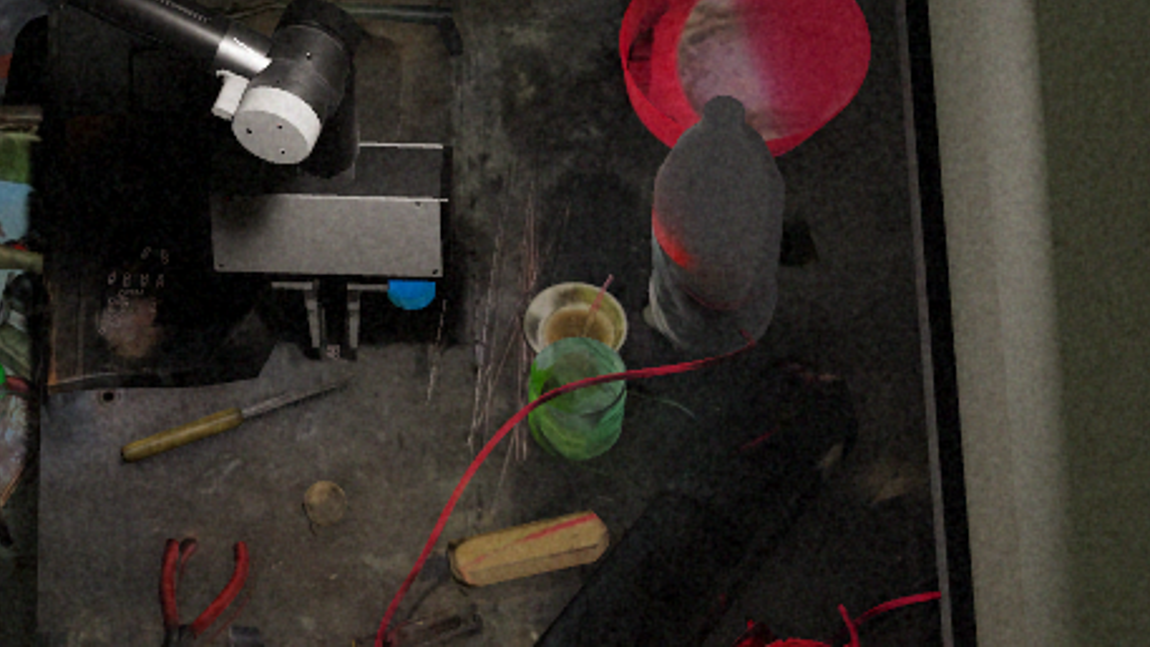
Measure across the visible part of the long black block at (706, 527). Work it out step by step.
Real span ~ 8.0 cm
Edge pixels: (661, 489), (759, 570)
Apparent span = sqrt((759 - 661)**2 + (570 - 489)**2) = 127 px
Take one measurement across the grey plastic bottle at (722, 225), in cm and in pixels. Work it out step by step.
Real span ~ 8.1 cm
Edge pixels: (652, 220), (782, 230)
Apparent span = sqrt((782 - 652)**2 + (230 - 220)**2) = 130 px
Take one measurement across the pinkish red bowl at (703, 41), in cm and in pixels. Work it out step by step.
Real span ~ 16.5 cm
Edge pixels: (619, 40), (870, 59)
Apparent span = sqrt((870 - 619)**2 + (59 - 40)**2) = 252 px
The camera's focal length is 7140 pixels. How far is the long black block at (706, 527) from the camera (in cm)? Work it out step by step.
Depth = focal length * real span / apparent span = 7140 * 8.0 / 127 = 449.8 cm
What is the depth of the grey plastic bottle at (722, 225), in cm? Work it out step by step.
Depth = focal length * real span / apparent span = 7140 * 8.1 / 130 = 444.9 cm
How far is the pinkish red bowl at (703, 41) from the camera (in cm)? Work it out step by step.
Depth = focal length * real span / apparent span = 7140 * 16.5 / 252 = 467.5 cm
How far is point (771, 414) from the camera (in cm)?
449.0
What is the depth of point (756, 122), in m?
4.66
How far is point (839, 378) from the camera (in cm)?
450.8
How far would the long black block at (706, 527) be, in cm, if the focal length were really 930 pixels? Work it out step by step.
Depth = focal length * real span / apparent span = 930 * 8.0 / 127 = 58.6 cm
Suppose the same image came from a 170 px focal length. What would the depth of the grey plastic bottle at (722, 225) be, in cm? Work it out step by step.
Depth = focal length * real span / apparent span = 170 * 8.1 / 130 = 10.6 cm
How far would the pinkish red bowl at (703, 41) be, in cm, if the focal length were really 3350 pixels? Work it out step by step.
Depth = focal length * real span / apparent span = 3350 * 16.5 / 252 = 219.3 cm
